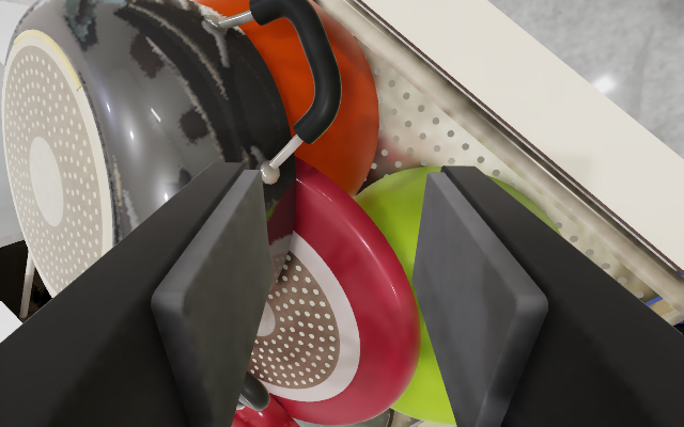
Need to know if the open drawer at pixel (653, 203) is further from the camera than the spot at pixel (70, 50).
No.
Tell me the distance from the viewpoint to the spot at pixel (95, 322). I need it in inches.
1.0 inches.
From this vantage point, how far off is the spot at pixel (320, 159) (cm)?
23.6 centimetres.
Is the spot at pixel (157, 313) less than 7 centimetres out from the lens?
Yes.
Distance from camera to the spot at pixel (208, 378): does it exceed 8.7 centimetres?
No.
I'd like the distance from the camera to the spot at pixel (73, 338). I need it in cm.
2.5 centimetres.
